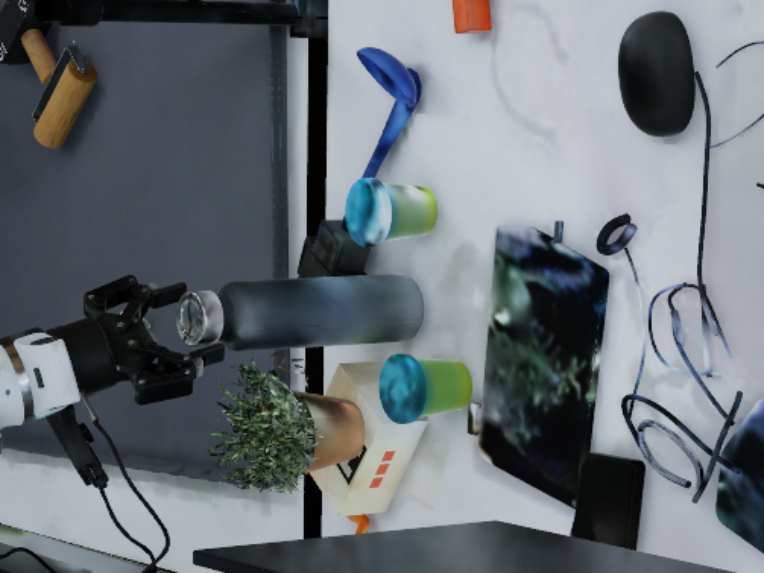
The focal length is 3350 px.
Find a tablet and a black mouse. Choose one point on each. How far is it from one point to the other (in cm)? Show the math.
Tablet: pixel (549, 344), depth ≈ 334.3 cm
Black mouse: pixel (644, 98), depth ≈ 315.6 cm
Gap across the image ≈ 24.9 cm
Depth gap = 334.3 − 315.6 = 18.7 cm
Total distance = √(gap across the image² + depth gap²) = √(24.9² + 18.7²) = 31.1 cm
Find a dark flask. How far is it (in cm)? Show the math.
Location: (322, 318)
Edge pixels: (318, 278), (322, 346)
Size in the image = √((322 − 318)² + (346 − 278)²) = 68 px
Actual size ≈ 7.0 cm
Depth = focal length × actual size / size in the image = 3350 × 7.0 / 68 = 344.9 cm
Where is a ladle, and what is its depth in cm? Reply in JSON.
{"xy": [378, 67], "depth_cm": 354.1}
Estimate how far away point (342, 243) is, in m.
3.57
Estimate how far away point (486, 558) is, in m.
2.82
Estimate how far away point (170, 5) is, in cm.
357.5
